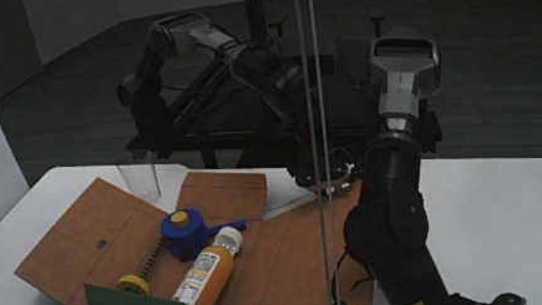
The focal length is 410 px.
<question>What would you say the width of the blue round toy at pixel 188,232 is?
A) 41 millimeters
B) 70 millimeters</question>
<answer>B) 70 millimeters</answer>
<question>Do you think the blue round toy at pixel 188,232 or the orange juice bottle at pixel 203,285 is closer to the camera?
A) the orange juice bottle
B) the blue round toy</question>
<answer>A) the orange juice bottle</answer>
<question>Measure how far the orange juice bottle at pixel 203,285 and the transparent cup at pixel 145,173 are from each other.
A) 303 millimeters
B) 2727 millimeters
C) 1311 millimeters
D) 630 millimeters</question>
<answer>A) 303 millimeters</answer>
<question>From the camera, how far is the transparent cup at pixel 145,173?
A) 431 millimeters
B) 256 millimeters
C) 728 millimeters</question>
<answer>C) 728 millimeters</answer>
